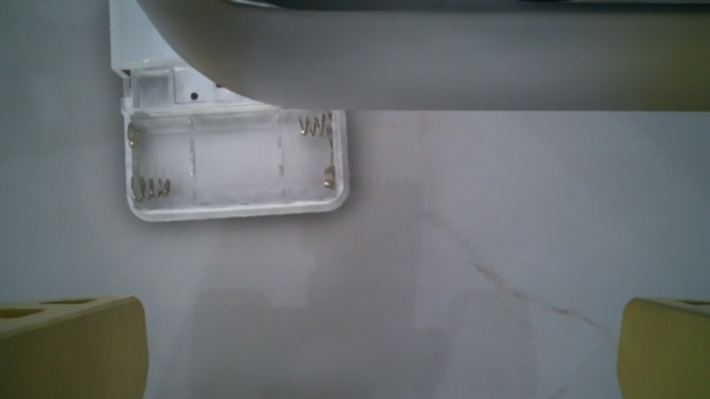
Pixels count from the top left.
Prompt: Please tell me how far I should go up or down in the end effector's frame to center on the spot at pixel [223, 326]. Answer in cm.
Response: down 3.1 centimetres

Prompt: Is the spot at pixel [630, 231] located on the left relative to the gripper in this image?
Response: no

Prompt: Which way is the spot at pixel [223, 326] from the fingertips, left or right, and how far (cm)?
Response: left 3.6 centimetres

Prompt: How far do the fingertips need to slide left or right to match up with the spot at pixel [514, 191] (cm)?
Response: right 3.6 centimetres

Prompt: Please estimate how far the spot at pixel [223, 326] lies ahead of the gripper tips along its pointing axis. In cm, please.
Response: 6.0 centimetres

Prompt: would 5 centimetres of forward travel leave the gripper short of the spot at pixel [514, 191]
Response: yes

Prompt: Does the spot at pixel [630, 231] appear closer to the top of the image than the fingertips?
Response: yes

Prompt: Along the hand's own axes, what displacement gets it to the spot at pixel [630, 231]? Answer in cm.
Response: right 6.5 centimetres; down 1.0 centimetres; forward 7.1 centimetres

